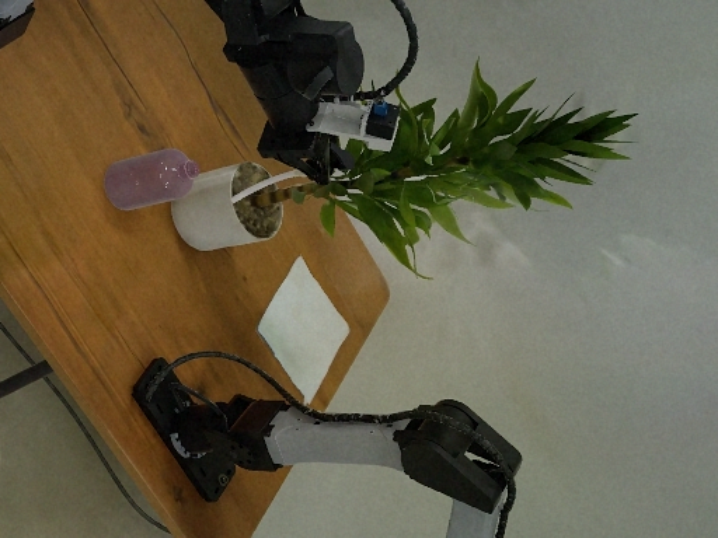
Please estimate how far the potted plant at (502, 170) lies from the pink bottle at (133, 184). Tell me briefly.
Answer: 47 cm
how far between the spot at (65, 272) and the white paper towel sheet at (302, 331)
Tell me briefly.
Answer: I get 46 cm.
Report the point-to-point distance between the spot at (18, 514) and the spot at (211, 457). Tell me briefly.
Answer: It's about 83 cm.
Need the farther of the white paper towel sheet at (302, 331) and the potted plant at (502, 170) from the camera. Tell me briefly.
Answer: The white paper towel sheet lies farther out.
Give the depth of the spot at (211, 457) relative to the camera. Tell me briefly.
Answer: The camera is 246 cm from the spot at (211, 457).
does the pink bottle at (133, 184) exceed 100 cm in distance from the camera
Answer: yes
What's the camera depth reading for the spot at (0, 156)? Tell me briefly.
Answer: It's about 227 cm away.
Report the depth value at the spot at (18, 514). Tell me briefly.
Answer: About 318 cm.
